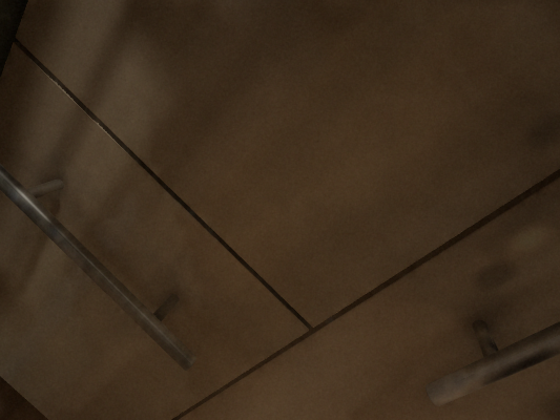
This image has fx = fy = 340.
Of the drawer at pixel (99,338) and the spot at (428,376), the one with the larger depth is the drawer at pixel (99,338).
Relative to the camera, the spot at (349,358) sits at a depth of 24.0 centimetres.
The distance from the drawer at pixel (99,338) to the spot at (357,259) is 25.0 centimetres.
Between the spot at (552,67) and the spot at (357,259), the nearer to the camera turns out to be the spot at (552,67).
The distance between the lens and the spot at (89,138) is 22.9 centimetres.
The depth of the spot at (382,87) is 17.3 centimetres.
